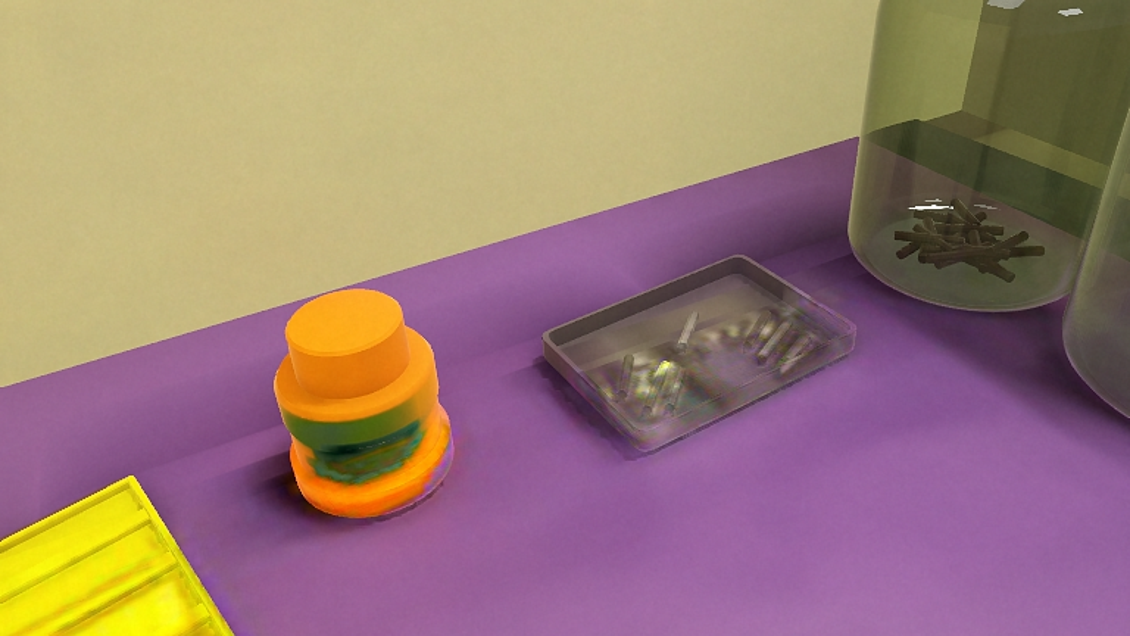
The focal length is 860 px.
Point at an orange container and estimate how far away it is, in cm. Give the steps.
Location: (343, 437)
Opposite edges: (335, 291), (386, 513)
Apparent size = √((386 − 335)² + (513 − 291)²) = 228 px
Actual size ≈ 7.3 cm
Depth = focal length × actual size ÷ apparent size = 860 × 7.3 ÷ 228 = 27.5 cm
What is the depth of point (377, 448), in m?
0.266
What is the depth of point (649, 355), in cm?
33.8
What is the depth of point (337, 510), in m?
0.277
